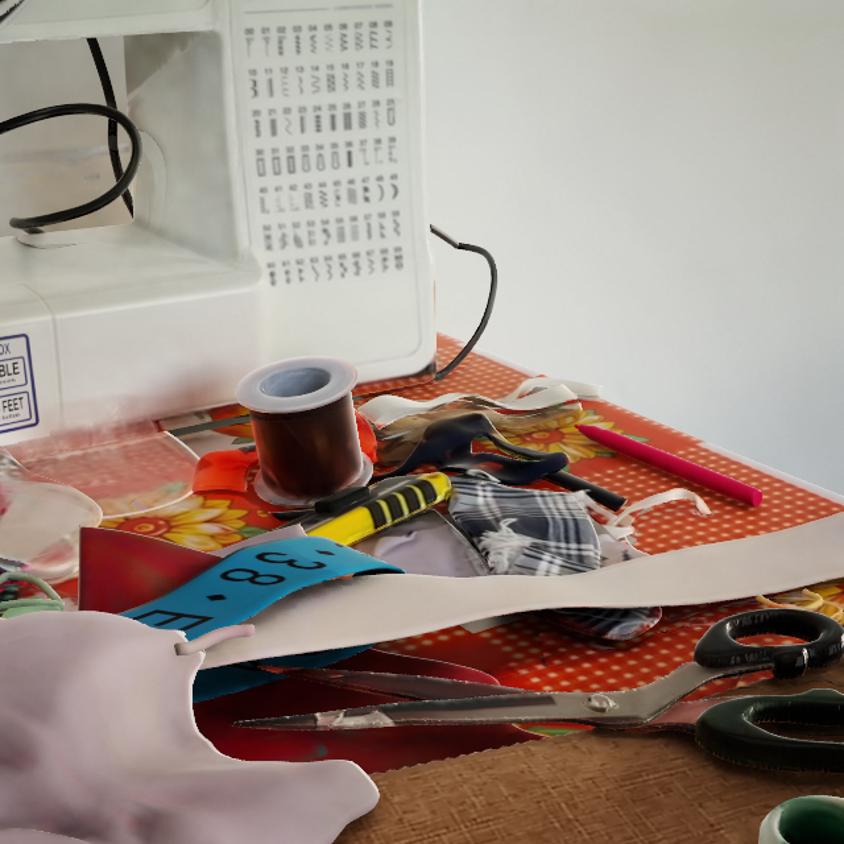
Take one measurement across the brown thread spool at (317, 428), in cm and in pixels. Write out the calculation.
Physical size ≈ 5.0 cm
Opposite edges: (254, 441), (355, 421)
Apparent size = √((355 − 254)² + (441 − 421)²) = 103 px
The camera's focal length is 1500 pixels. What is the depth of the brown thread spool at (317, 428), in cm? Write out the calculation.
Depth = focal length × physical size ÷ apparent size = 1500 × 5.0 ÷ 103 = 72.8 cm
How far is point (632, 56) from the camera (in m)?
1.23
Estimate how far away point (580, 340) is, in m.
1.29
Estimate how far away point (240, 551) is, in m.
0.58
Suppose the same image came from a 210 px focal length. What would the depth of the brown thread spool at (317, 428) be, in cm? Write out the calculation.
Depth = focal length × physical size ÷ apparent size = 210 × 5.0 ÷ 103 = 10.2 cm
